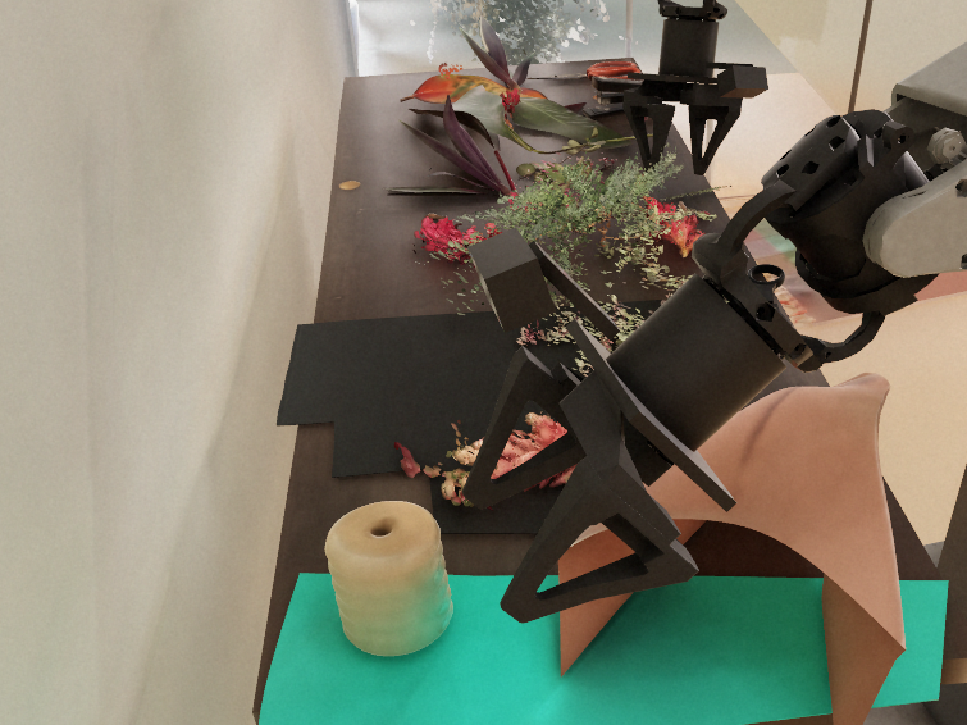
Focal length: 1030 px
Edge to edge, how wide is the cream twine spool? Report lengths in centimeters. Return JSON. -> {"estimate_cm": 7}
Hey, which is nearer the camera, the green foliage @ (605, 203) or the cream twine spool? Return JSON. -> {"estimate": "cream twine spool"}
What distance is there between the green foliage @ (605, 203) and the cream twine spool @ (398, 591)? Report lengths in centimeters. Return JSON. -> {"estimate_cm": 50}
